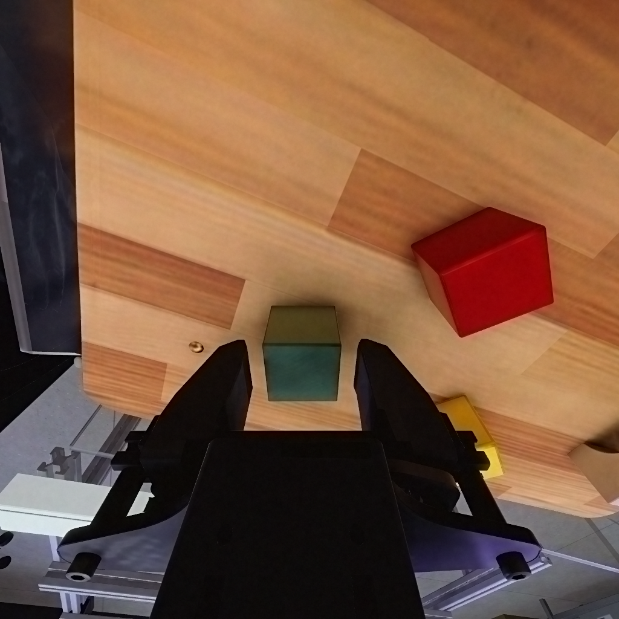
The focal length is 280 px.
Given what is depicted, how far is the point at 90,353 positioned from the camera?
5.39 inches

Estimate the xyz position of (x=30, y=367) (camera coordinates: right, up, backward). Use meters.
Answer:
(-0.257, -0.054, -0.254)

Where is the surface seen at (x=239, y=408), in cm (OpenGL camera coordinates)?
(-2.4, -3.3, -9.3)

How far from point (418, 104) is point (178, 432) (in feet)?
0.386

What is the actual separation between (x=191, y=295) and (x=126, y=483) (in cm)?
7.1

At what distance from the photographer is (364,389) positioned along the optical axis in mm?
95

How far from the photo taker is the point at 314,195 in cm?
10.0

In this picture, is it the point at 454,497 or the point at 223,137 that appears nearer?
the point at 454,497

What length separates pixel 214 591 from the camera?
0.029 m

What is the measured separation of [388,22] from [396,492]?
115 mm

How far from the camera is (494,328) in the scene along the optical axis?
0.130 meters

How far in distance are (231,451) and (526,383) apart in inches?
6.59

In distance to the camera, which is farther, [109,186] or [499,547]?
[109,186]

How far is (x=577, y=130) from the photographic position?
0.090 metres

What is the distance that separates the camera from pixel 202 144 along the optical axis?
91 millimetres

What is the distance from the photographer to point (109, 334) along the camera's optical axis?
0.131 metres

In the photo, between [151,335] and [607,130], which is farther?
[151,335]
